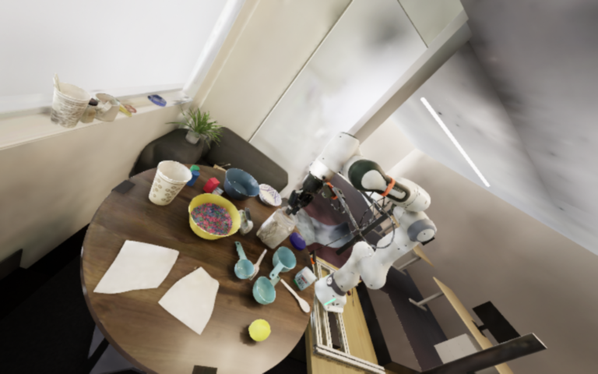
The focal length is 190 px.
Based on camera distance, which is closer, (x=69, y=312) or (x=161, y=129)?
(x=69, y=312)

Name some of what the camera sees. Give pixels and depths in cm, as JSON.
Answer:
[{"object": "patterned paper cup", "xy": [167, 182], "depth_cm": 52.8}, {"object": "mug", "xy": [107, 107], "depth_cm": 82.5}, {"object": "rice jar", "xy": [270, 235], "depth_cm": 74.6}, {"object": "dark blue bowl", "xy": [241, 187], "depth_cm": 92.8}]

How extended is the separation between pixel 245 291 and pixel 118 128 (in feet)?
3.627

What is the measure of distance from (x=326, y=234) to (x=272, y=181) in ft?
3.396

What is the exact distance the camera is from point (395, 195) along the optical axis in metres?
0.632

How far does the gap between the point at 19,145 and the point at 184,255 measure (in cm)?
67.3

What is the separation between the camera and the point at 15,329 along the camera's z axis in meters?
0.860

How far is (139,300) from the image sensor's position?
1.322ft

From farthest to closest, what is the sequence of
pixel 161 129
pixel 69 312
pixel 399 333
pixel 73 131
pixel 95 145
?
pixel 161 129
pixel 399 333
pixel 69 312
pixel 95 145
pixel 73 131

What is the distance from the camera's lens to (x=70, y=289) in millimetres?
1049

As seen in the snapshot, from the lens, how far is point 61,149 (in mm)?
758

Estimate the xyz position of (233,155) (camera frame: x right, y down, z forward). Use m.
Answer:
(-0.679, -0.325, 1.932)

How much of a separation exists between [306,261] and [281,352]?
377mm

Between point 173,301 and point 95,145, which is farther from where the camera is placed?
point 95,145

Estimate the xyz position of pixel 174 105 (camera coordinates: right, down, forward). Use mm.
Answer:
(-940, -616, 1417)

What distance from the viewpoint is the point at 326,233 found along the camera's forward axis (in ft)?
8.297

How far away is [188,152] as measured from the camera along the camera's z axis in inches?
60.25

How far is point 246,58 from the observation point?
1785 millimetres
